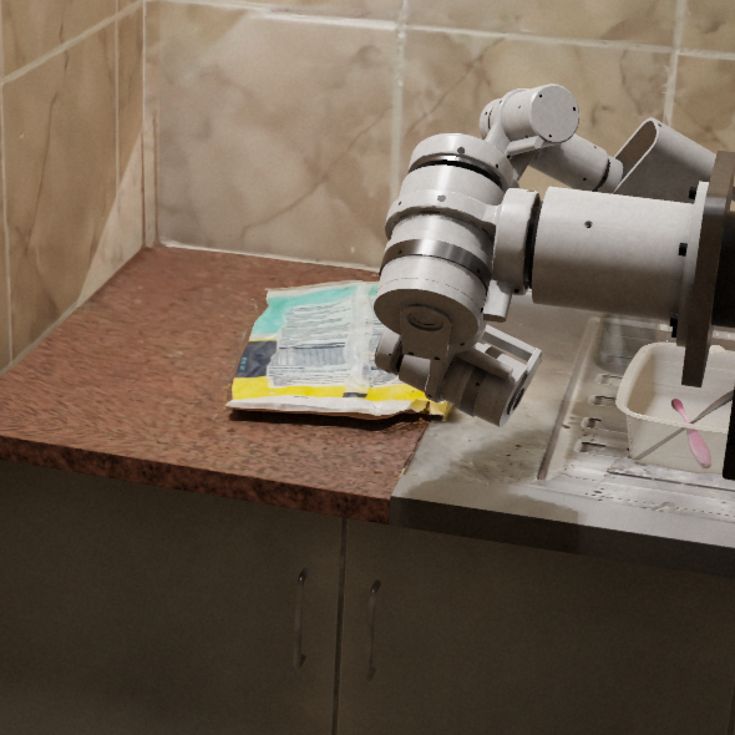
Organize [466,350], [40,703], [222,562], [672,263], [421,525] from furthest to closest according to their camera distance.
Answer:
[40,703], [222,562], [421,525], [466,350], [672,263]

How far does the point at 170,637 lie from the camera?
2090mm

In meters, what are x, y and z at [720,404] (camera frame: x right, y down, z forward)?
(0.397, 0.041, 2.080)

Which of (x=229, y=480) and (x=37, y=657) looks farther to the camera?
(x=37, y=657)

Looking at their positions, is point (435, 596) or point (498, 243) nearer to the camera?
point (498, 243)

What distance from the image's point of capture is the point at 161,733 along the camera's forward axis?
7.038 ft

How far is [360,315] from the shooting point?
7.344 feet

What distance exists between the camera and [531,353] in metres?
1.782

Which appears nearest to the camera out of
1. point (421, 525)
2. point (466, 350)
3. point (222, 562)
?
point (466, 350)

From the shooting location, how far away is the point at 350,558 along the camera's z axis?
199.0 centimetres

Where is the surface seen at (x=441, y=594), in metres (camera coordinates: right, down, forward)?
(0.079, 0.243, 1.978)

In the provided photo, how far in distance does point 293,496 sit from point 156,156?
0.749 m

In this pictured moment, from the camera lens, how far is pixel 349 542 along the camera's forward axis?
1.983 m

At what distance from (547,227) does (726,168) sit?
0.144 m

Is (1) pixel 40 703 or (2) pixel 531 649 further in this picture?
(1) pixel 40 703

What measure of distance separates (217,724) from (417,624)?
287 mm

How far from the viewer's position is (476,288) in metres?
1.432

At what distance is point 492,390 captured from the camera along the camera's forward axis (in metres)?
1.756

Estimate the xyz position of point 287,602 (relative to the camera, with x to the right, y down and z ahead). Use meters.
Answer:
(-0.088, 0.257, 2.032)

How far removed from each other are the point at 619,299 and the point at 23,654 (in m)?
1.016

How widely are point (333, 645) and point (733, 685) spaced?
433 millimetres

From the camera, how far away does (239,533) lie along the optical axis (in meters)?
2.014

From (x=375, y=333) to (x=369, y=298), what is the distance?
0.297 feet
